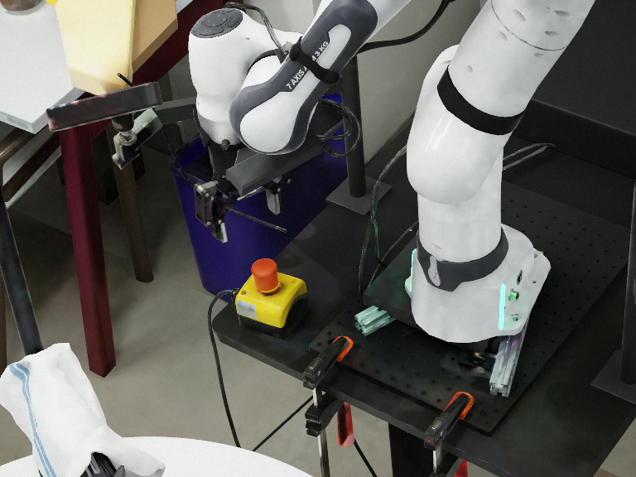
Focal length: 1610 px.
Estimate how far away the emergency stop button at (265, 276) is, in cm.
231.4
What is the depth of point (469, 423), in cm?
217.9
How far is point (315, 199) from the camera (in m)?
3.515
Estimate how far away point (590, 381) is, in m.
2.234
